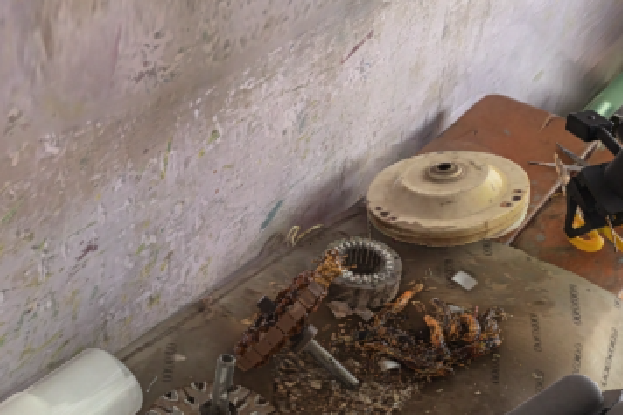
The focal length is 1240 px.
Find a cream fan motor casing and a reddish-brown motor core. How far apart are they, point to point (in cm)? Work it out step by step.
Cream fan motor casing: at (406, 191), depth ≈ 149.7 cm
Reddish-brown motor core: at (307, 289), depth ≈ 123.5 cm
Difference across the image ≈ 13.9 cm
Depth difference = 149.7 - 123.5 = 26.2 cm
Total distance = √(difference across the image² + depth difference²) = √(13.9² + 26.2²) = 29.7 cm
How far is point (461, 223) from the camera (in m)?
1.447
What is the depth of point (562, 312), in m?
1.433
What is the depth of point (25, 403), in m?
1.100
